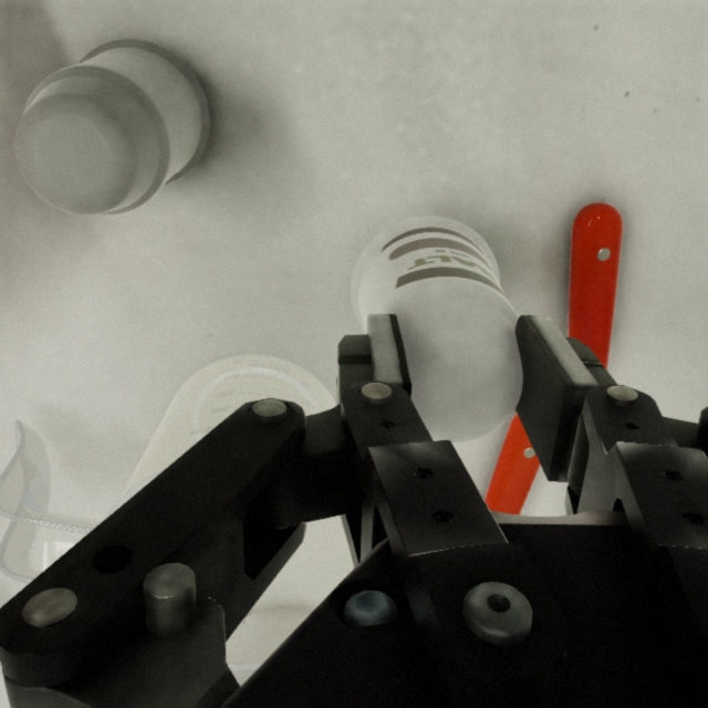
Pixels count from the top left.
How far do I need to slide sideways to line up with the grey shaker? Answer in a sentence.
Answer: Centering the tool tip on the grey shaker calls for a sideways translation of 0.082m to the left.
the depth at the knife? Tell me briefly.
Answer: Measured from the camera, the knife is 0.250m away.
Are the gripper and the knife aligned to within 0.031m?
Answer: no
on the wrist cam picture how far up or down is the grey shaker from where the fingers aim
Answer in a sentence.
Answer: In the end effector frame, the vertical misalignment between the approach axis and the grey shaker is 0.051m up.
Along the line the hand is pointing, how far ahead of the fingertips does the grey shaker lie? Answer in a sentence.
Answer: Along where the gripper points, the separation between its tips and the grey shaker is 0.025m.
